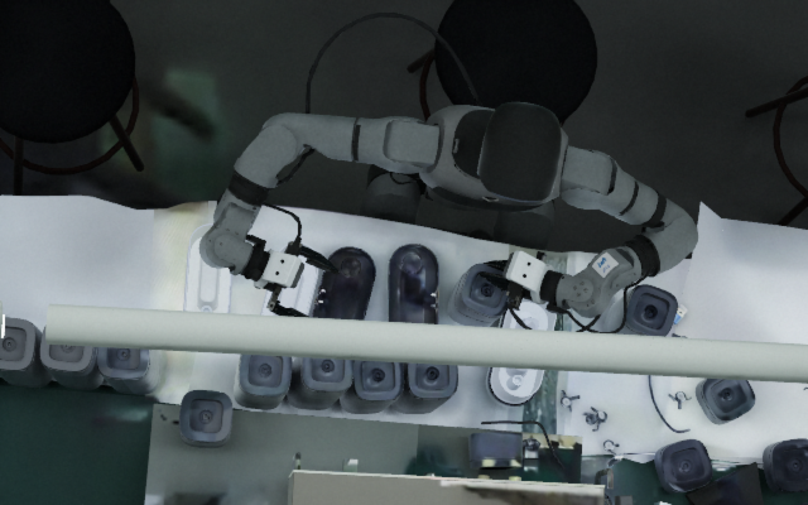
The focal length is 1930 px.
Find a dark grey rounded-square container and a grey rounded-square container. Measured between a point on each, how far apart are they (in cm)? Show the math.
Dark grey rounded-square container: at (692, 463), depth ~ 312.1 cm
Grey rounded-square container: at (216, 421), depth ~ 289.9 cm
Gap in the image plane ~ 75.2 cm
Depth gap = 312.1 - 289.9 = 22.2 cm
Total distance = sqrt(gap in the image plane**2 + depth gap**2) = sqrt(75.2**2 + 22.2**2) = 78.4 cm
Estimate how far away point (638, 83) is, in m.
4.059
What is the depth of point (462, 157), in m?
2.864
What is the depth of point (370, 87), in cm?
399.8
